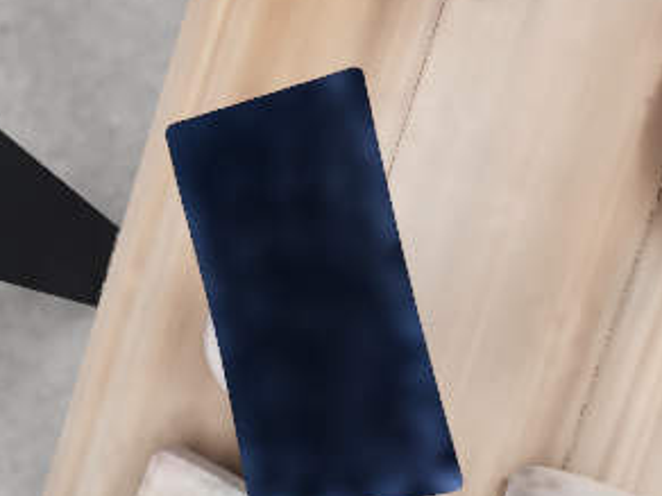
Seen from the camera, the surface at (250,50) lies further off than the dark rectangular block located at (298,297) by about 18 cm.
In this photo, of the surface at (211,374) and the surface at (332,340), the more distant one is the surface at (211,374).
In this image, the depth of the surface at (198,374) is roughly 25 cm.
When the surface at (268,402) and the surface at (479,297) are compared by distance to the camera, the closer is the surface at (268,402).
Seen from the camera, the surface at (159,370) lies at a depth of 25 cm.
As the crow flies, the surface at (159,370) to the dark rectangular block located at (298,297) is 17 cm.
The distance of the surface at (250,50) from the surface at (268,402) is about 25 cm.
